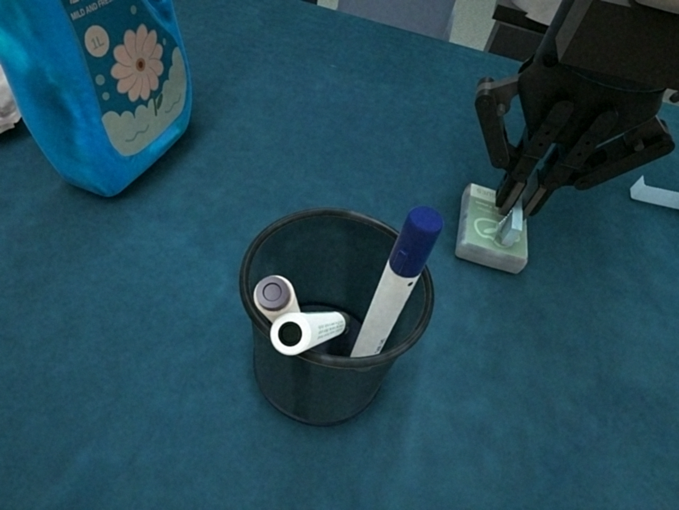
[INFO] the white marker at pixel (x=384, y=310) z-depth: 20 centimeters.
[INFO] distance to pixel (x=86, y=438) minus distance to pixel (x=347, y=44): -32 centimeters.
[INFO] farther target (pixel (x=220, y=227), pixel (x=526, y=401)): Pixel (x=220, y=227).
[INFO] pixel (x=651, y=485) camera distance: 25 centimeters.
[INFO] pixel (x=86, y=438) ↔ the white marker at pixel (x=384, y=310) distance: 18 centimeters.
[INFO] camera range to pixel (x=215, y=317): 28 centimeters.
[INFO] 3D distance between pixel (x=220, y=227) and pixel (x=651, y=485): 34 centimeters.
